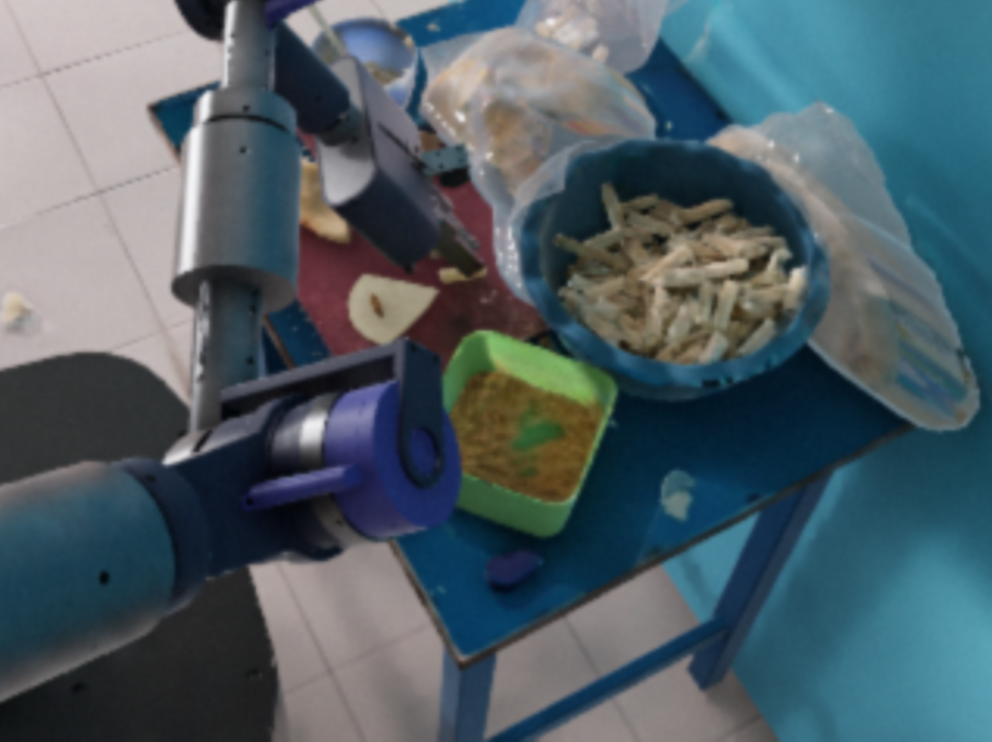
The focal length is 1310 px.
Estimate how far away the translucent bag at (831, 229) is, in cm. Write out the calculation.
Physical span ≈ 28.0 cm
Edge pixels: (773, 115), (933, 429)
Span in pixels = √((933 - 773)² + (429 - 115)²) = 352 px
Depth = focal length × physical span / span in pixels = 1310 × 28.0 / 352 = 104.2 cm
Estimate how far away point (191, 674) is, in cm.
124.0
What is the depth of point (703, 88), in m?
1.254
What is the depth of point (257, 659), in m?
1.252
